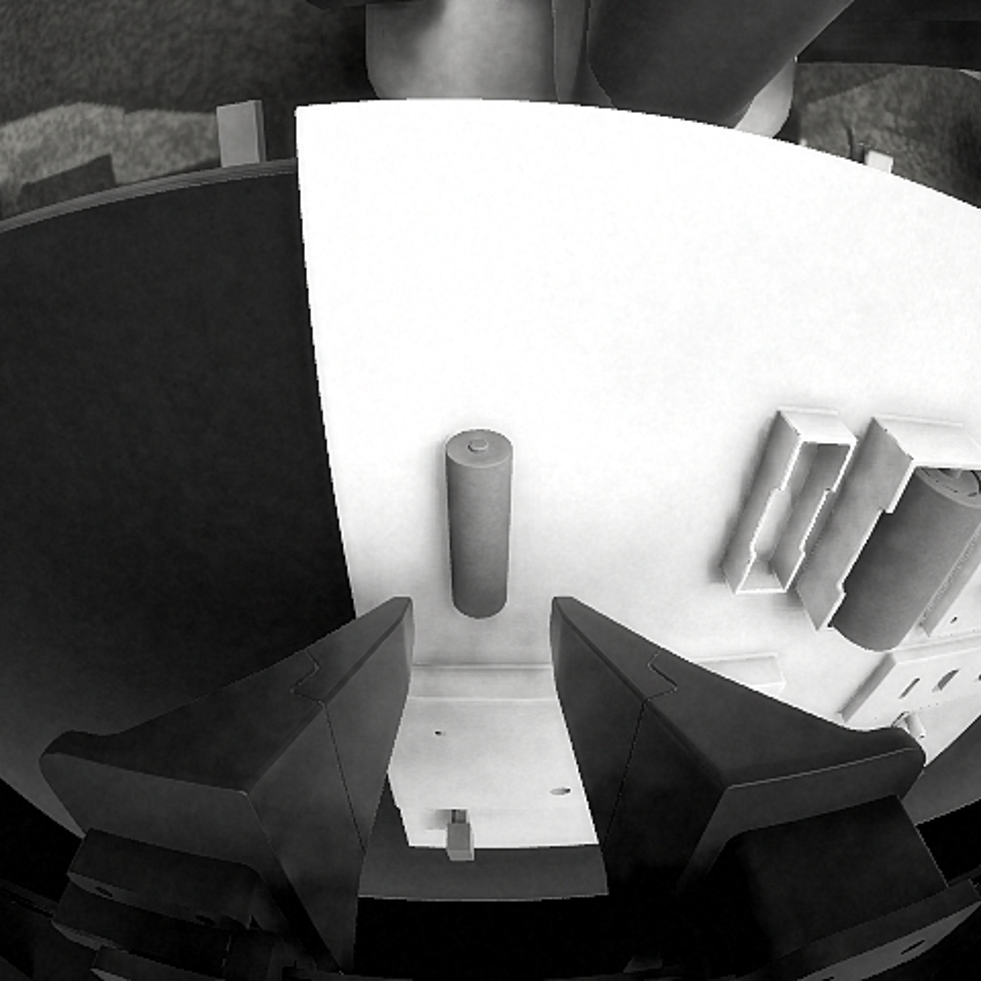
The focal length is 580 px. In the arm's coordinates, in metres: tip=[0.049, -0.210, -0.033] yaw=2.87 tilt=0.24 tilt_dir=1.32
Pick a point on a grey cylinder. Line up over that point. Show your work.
Grey cylinder: at (473, 454)
Going straight down, the gripper lands at: (481, 548)
Offset right in the image ~ -0.001 m
Offset up in the image ~ 0.023 m
Image right, in the arm's axes = (cos(yaw), sin(yaw)) = (cos(2.87), sin(2.87)) = (-0.963, 0.268)
Image up, in the arm's axes = (-sin(yaw), cos(yaw)) = (-0.268, -0.963)
Move = offset right * image right + offset up * image up = -0.001 * (-0.963, 0.268) + 0.023 * (-0.268, -0.963) = (-0.005, -0.022) m
Goal = tip + move = (0.049, -0.210) + (-0.005, -0.022) = (0.044, -0.232) m
Length of the move = sqrt((-0.005)**2 + (-0.022)**2) = 0.023 m
Lined up before the move (within 0.02 m)? 0.023 >= 0.02, so no
